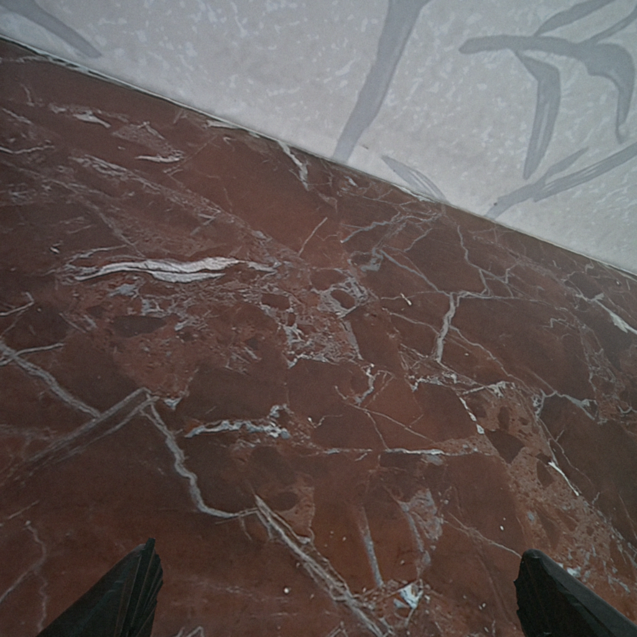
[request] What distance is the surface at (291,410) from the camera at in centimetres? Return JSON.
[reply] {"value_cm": 24.3}
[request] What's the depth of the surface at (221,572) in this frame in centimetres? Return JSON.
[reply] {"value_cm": 18.5}
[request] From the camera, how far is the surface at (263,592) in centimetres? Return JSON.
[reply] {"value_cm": 18.7}
